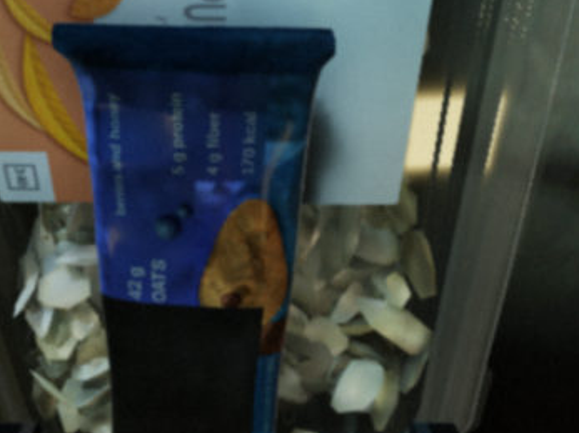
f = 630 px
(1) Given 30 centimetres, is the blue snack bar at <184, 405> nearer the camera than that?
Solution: Yes.
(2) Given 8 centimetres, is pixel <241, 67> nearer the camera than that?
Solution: No.
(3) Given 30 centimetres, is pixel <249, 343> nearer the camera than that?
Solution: Yes.
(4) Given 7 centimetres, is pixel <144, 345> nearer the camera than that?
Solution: No.
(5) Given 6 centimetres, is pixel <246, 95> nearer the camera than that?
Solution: No.
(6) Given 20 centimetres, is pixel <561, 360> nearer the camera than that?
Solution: No.
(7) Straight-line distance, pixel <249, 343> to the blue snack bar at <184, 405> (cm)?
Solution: 2.8
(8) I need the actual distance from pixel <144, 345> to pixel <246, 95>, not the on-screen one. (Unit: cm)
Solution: 6.7
